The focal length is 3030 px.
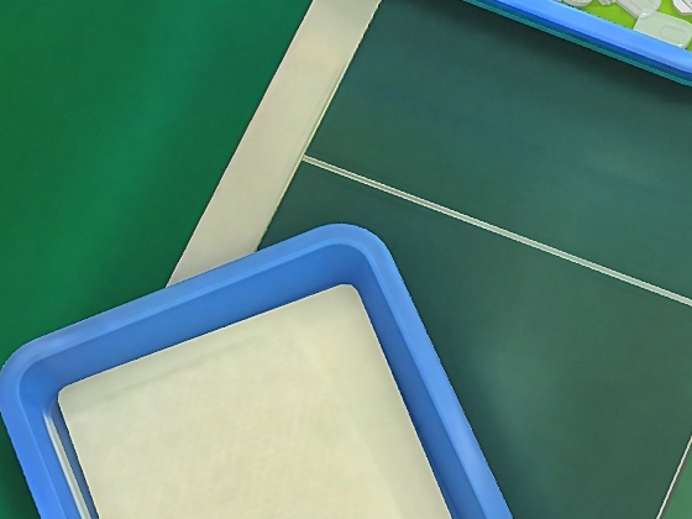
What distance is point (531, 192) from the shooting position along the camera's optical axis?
6.237 ft

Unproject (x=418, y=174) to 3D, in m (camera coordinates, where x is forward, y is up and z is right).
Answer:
(1.911, 0.053, 0.046)

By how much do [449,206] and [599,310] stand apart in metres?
0.118

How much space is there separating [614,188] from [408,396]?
19.3 centimetres

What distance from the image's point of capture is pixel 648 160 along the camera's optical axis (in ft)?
6.251

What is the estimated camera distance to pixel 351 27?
195.6 cm

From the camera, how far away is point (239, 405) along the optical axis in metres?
1.842

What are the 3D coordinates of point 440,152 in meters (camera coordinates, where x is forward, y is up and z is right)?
(1.917, 0.068, 0.060)

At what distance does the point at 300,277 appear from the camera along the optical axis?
1.862m

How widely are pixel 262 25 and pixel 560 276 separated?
0.269 meters

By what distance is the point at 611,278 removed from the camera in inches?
73.71

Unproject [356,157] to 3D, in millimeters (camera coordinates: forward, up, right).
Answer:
(1919, 65, 7)

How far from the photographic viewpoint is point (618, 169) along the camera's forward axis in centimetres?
190.4

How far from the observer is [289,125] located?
192.8cm

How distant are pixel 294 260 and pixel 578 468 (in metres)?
0.214

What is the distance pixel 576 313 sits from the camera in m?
1.864

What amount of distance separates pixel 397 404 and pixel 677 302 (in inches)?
7.31
